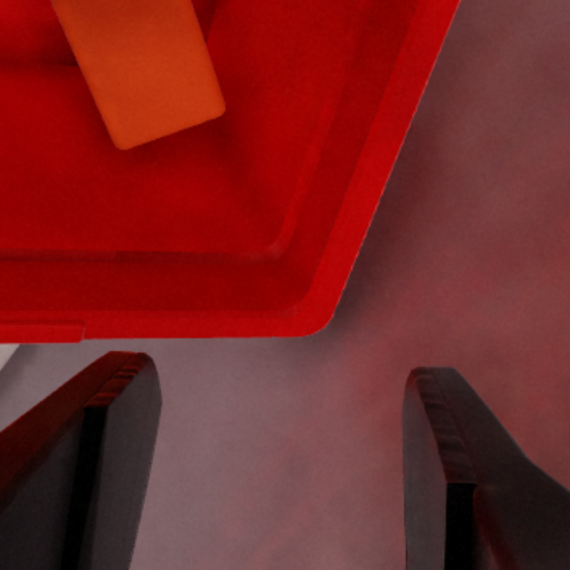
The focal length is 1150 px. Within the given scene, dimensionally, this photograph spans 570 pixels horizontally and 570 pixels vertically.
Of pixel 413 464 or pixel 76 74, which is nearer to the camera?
pixel 413 464

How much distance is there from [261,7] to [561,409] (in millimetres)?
96

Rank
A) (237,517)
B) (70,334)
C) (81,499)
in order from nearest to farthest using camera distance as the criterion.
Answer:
(81,499), (70,334), (237,517)

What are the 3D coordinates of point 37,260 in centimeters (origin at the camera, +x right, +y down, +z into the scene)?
(-4.2, -0.4, 19.7)

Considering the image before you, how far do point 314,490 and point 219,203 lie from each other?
0.185ft

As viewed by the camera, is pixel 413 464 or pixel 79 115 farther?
pixel 79 115

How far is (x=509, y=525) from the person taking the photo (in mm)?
93

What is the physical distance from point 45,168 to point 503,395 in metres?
0.093

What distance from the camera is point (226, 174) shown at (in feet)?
0.736

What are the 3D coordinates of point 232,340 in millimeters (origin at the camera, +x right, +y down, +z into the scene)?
(-11, 12, 245)

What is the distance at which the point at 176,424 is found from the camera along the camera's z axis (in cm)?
25.2

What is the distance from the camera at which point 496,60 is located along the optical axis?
204 millimetres

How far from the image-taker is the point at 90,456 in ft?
0.397

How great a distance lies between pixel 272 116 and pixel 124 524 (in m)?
0.096

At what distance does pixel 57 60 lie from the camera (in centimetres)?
23.4

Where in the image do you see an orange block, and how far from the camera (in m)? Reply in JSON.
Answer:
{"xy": [144, 36], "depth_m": 0.199}

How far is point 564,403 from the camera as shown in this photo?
0.166m

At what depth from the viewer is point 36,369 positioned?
32.2cm
